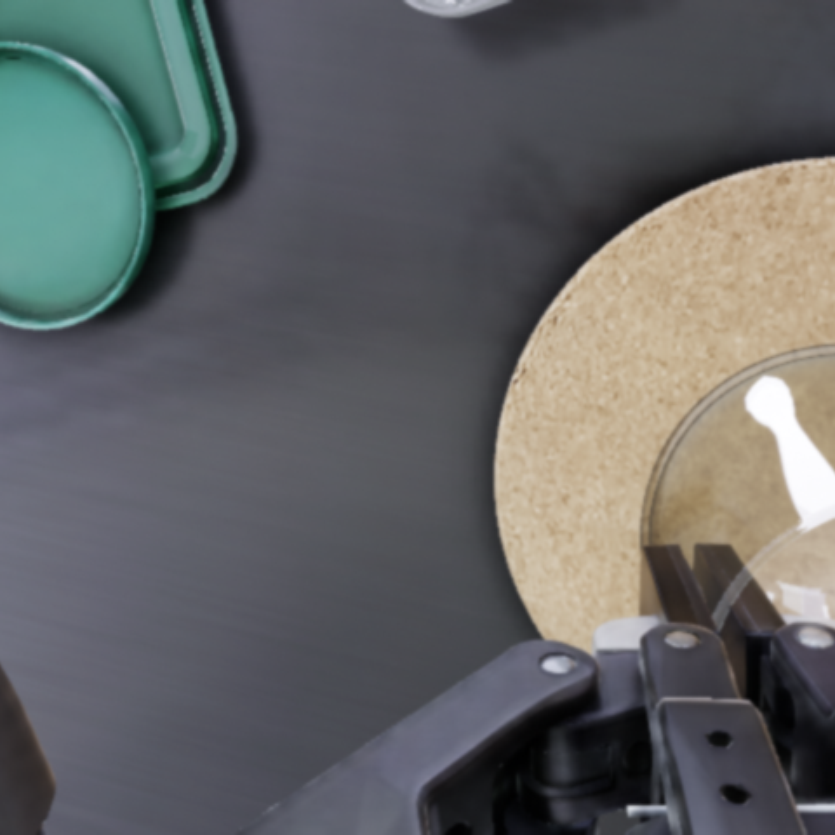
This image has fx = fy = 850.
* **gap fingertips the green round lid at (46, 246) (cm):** 22
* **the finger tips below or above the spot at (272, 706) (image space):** above
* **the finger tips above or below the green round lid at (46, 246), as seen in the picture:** below
